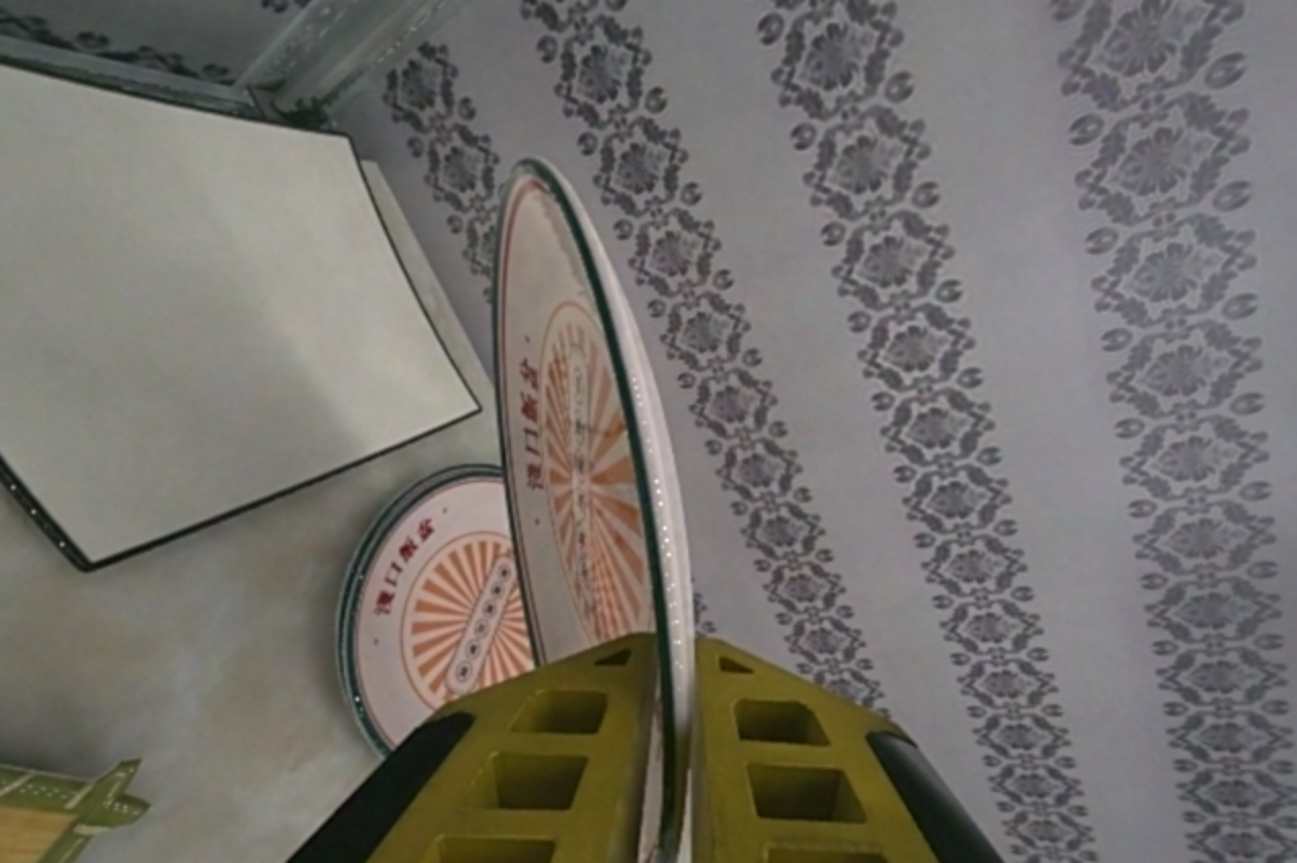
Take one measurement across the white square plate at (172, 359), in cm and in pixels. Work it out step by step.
Physical size ≈ 21.8 cm
Opposite edges: (62, 73), (249, 510)
Size in the image = √((249 − 62)² + (510 − 73)²) = 475 px
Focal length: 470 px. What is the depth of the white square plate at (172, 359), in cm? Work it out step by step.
Depth = focal length × physical size / size in the image = 470 × 21.8 / 475 = 21.6 cm
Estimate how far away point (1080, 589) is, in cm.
34.3
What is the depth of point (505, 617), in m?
0.355
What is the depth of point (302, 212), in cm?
30.1
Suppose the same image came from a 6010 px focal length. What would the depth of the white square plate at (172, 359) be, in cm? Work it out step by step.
Depth = focal length × physical size / size in the image = 6010 × 21.8 / 475 = 275.8 cm
